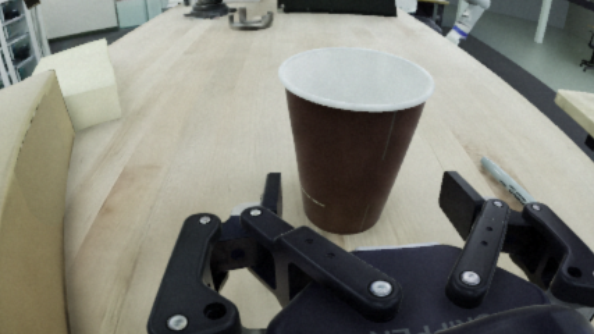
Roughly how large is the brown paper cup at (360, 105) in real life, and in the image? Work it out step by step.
Actual span ≈ 11.5 cm
Edges: (350, 47), (381, 212)
Span in pixels = √((381 - 350)² + (212 - 47)²) = 168 px
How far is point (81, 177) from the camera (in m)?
0.244
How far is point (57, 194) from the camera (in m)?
0.197
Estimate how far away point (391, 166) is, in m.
0.174
